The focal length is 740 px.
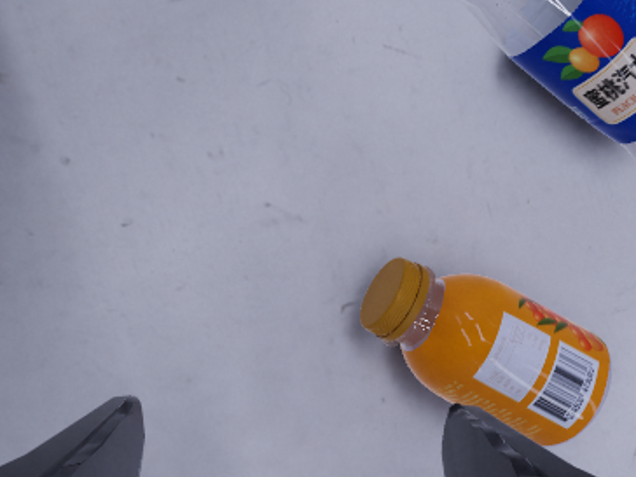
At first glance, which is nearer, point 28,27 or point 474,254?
point 28,27

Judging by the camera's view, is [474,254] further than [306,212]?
Yes

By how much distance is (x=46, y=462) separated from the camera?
98 mm

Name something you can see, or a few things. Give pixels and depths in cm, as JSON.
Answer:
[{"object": "orange plastic bottle", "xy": [495, 357], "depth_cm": 33.2}]

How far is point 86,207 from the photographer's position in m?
0.338

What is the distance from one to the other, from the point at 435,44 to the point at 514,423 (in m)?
0.194

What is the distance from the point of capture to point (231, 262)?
1.176 feet

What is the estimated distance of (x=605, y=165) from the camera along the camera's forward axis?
41.9cm

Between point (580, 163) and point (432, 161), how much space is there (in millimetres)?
90

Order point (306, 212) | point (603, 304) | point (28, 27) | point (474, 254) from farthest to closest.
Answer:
point (603, 304), point (474, 254), point (306, 212), point (28, 27)

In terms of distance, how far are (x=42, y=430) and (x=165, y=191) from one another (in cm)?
12.6

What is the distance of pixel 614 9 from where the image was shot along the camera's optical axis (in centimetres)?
34.6

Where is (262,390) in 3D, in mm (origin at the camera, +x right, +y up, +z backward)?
(-28, -77, -366)

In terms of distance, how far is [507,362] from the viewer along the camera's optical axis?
0.334 m

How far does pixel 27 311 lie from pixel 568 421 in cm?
25.8

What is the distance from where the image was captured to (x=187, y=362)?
1.162ft

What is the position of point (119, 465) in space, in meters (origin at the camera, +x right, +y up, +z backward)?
(-0.034, -0.039, -0.122)

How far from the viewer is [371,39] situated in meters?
0.375
